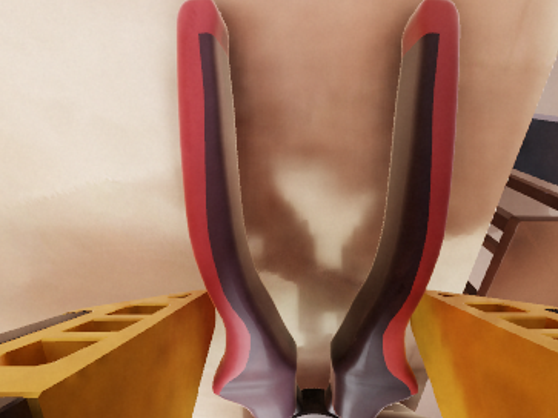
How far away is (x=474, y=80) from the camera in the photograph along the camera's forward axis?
0.079 meters

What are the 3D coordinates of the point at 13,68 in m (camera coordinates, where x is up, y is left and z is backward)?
(0.044, 0.082, -0.087)

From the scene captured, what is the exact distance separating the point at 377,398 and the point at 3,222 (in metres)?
0.154

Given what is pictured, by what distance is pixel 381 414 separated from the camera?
136mm

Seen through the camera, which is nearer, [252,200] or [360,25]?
[360,25]

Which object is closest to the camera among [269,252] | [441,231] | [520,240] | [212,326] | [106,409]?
[106,409]

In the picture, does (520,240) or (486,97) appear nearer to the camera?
(486,97)

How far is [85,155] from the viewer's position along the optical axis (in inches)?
3.90

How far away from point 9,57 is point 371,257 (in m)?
0.145

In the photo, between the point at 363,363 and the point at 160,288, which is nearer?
the point at 363,363

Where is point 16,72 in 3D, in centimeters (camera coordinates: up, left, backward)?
(4.3, 8.2, -8.8)

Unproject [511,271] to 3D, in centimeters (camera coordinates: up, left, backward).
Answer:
(-14.5, -54.2, -54.6)

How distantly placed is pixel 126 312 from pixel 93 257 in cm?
6.6

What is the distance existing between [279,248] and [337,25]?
84mm

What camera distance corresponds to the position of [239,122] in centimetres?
9.0

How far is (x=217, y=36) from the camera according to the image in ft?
0.221

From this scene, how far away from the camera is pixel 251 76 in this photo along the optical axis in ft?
0.274

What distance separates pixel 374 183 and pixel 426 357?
0.061 metres

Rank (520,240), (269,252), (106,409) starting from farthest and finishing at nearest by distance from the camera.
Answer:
(520,240) > (269,252) > (106,409)

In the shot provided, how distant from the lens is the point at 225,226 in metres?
0.070

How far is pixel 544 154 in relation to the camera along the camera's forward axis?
0.177m

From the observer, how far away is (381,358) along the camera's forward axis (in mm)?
71

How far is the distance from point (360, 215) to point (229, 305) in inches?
2.44
